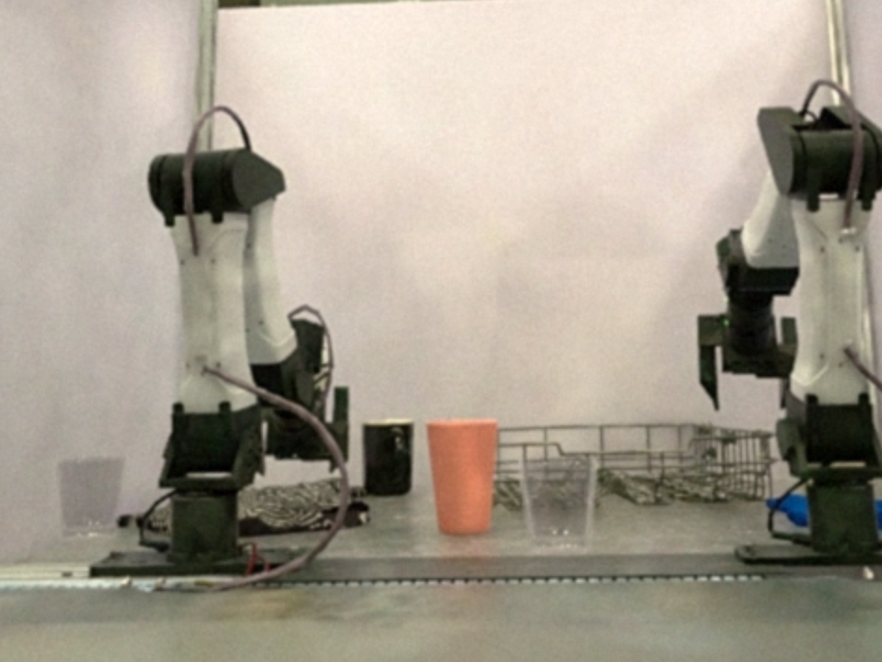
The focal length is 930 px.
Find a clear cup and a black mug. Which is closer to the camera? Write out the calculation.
Clear cup: pixel (551, 487), depth ≈ 95.8 cm
Black mug: pixel (381, 476), depth ≈ 146.8 cm
Depths: 95.8 < 146.8
Closer: clear cup
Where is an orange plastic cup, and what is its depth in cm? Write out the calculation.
Pixel: (463, 493)
Edge pixels: (461, 419), (461, 534)
Size in pixels = 534 - 419 = 115 px
Physical size ≈ 13.4 cm
Distance = focal length · physical size / size in pixels = 930 · 13.4 / 115 = 108.4 cm
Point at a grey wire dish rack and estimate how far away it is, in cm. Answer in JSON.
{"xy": [502, 493], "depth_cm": 146.6}
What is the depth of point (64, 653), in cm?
61.8
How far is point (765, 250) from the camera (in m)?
1.059
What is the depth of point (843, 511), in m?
0.859
